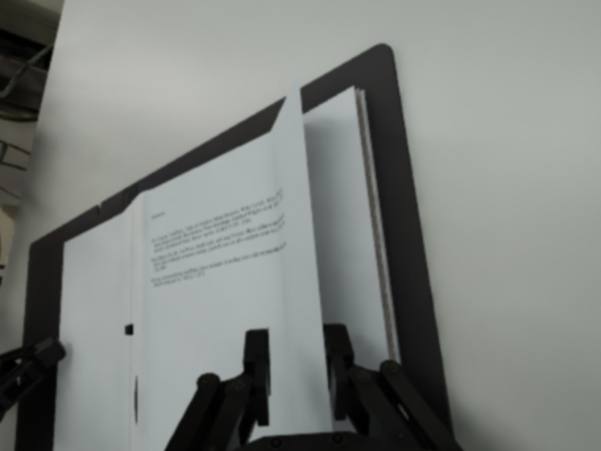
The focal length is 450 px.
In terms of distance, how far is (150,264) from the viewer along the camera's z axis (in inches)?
12.08

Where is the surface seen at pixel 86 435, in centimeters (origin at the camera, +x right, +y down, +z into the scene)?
(-17.4, 17.1, 36.4)

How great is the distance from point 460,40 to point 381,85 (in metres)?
0.038

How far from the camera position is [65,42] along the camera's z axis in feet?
1.772

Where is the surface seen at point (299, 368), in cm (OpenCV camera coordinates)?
(0.0, 6.2, 19.7)

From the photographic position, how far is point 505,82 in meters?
0.172

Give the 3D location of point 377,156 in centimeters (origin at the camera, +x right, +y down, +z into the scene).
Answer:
(3.5, -3.2, 20.5)

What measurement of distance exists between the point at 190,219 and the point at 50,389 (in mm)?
276

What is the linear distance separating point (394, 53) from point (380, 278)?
105 mm

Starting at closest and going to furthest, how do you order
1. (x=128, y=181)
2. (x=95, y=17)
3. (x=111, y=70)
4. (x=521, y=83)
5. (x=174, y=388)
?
1. (x=521, y=83)
2. (x=174, y=388)
3. (x=128, y=181)
4. (x=111, y=70)
5. (x=95, y=17)

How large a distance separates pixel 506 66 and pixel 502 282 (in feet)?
0.270

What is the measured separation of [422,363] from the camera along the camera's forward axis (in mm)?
179

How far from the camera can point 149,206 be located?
31.7 cm

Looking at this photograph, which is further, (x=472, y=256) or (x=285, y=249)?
(x=285, y=249)

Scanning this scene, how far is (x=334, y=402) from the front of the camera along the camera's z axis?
0.500 ft

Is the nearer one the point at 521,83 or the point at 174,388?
the point at 521,83

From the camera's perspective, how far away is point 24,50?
0.603 m

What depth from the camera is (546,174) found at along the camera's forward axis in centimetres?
15.9

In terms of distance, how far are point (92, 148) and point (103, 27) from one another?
13.3cm

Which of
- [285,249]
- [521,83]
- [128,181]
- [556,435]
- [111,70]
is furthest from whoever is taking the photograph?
[111,70]

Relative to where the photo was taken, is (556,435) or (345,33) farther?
(345,33)

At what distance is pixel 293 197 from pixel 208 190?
0.090 m

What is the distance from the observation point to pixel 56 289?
0.452 m
